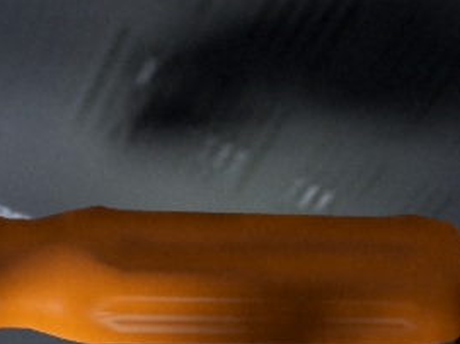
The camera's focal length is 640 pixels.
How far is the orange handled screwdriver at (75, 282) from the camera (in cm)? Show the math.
Actual span ≈ 1.8 cm
Opposite edges: (75, 340), (76, 209)
Span in pixels = sqrt((76 - 75)^2 + (340 - 209)^2) = 131 px
Depth = focal length * actual span / span in pixels = 640 * 1.8 / 131 = 8.8 cm
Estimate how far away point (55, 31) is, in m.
0.113
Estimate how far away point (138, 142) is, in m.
0.124
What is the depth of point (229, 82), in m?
0.120
